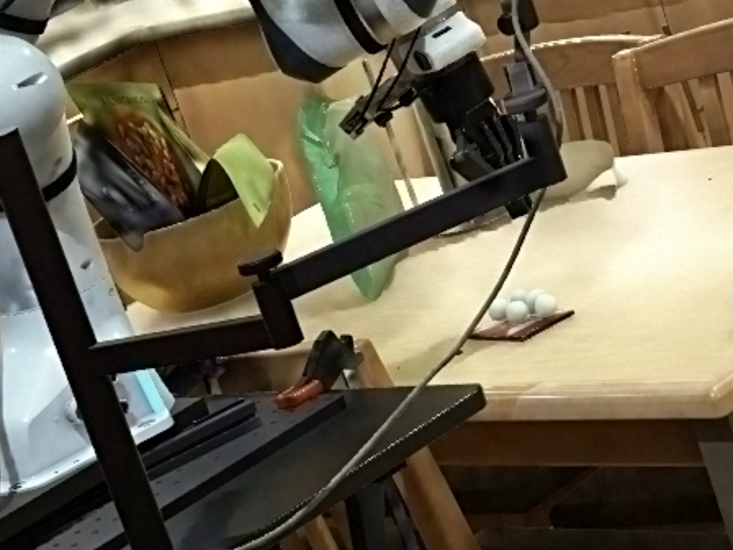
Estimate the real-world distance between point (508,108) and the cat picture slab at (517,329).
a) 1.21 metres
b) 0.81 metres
b
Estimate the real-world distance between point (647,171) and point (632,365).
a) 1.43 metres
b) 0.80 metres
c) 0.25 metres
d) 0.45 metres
b
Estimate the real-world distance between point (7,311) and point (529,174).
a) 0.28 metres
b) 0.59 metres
b
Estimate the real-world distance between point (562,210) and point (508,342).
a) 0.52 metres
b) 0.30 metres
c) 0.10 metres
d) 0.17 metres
a
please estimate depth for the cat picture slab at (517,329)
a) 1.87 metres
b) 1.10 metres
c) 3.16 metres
c
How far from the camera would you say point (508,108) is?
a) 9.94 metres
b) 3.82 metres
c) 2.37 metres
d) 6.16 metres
c
